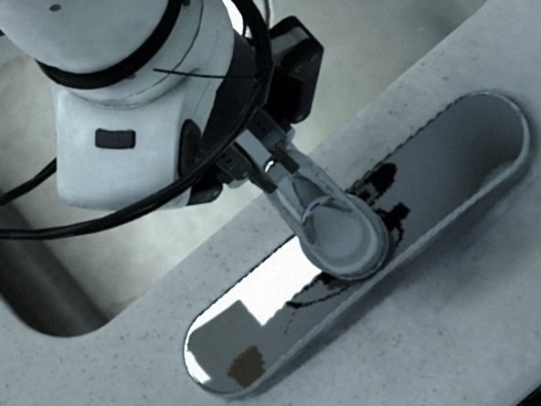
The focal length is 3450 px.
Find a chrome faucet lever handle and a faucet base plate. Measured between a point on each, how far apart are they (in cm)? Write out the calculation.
Chrome faucet lever handle: at (338, 239), depth: about 198.3 cm
Faucet base plate: at (253, 347), depth: about 207.2 cm
Offset in the image plane: about 8.8 cm
Depth offset = 207.2 - 198.3 = 8.9 cm
Total distance = sqrt(offset in the image plane^2 + depth offset^2) = sqrt(8.8^2 + 8.9^2) = 12.5 cm
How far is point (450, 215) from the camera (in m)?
2.069
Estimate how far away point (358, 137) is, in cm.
210.0
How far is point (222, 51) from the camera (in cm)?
168.9
